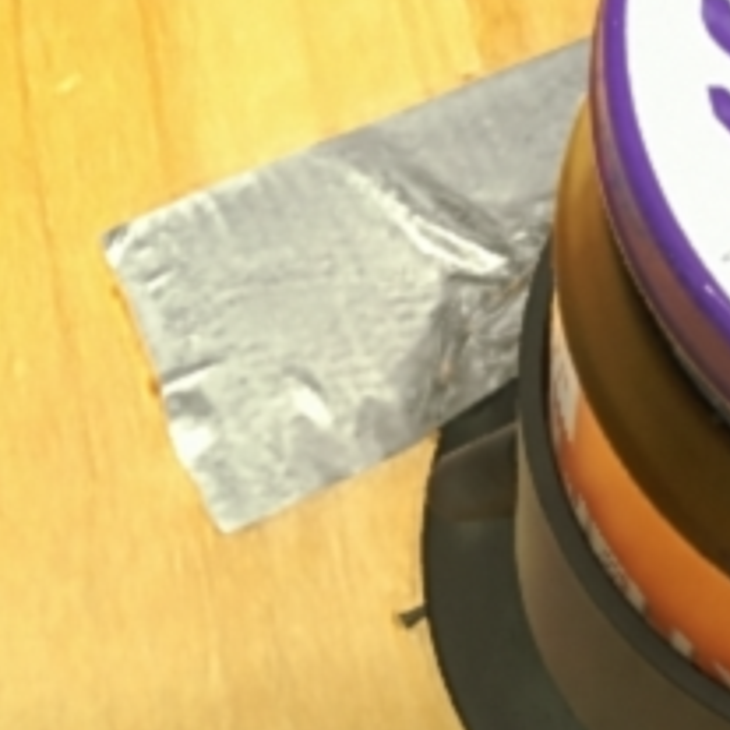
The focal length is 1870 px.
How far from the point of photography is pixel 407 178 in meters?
0.270

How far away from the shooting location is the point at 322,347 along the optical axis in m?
0.263

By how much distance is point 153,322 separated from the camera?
26.7cm

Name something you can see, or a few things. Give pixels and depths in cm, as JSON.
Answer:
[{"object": "black jar holder", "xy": [530, 664], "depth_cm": 23.7}]

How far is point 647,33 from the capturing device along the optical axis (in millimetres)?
122

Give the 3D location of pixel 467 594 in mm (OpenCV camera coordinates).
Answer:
(13, 30, 245)

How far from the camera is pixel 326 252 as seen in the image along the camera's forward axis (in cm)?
26.8

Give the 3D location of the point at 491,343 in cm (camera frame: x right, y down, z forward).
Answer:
(1.7, -0.3, 25.5)

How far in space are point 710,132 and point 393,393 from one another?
143mm

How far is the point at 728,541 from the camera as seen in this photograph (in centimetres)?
14.1

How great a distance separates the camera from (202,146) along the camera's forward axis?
0.275 meters

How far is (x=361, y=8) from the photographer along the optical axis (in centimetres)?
28.1

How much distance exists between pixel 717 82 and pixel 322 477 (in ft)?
0.467
